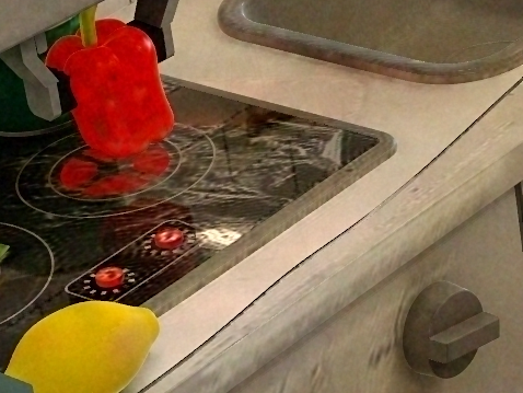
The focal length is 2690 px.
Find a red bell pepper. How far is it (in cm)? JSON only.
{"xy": [116, 114], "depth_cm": 116.9}
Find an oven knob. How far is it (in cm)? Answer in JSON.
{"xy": [433, 316], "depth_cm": 115.4}
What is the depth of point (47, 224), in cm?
117.9
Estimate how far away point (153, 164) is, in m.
1.214
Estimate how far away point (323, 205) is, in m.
1.162
